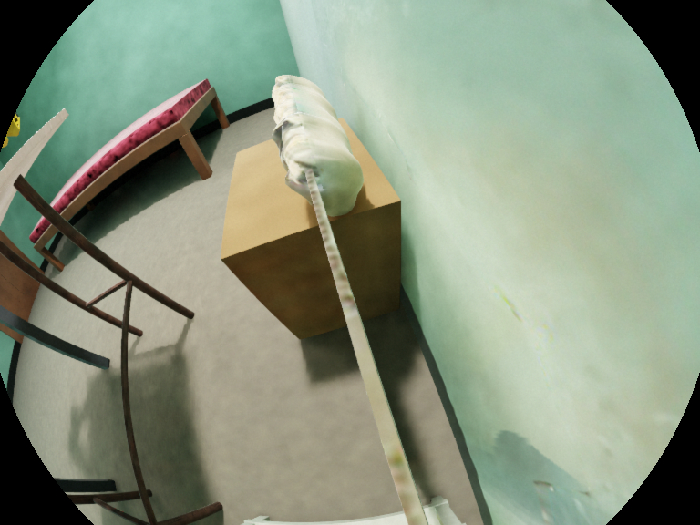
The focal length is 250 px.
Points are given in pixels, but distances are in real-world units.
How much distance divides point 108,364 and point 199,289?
1.869 ft

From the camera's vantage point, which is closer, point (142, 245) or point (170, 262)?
point (170, 262)

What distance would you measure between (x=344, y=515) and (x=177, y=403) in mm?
547

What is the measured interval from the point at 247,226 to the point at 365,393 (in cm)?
42.9

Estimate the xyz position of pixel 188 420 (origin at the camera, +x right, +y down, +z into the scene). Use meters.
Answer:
(-0.455, 0.444, 0.509)

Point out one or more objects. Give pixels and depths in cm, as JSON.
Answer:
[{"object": "thin upright panel", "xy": [403, 483], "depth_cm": 7.6}]

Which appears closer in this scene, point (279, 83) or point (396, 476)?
point (396, 476)

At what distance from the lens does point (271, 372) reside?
0.577 metres

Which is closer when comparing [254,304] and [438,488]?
[438,488]

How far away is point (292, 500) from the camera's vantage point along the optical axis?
0.380m

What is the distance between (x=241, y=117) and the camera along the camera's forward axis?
1741 millimetres

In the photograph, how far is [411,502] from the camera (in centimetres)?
6.9

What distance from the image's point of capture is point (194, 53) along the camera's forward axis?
117.1cm

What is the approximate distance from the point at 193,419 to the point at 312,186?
27.83 inches

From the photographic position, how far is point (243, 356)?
0.610 meters

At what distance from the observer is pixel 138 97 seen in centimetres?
122.0

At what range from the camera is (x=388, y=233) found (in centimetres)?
38.4

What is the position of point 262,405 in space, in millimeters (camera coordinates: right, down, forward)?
(-217, 351, 528)
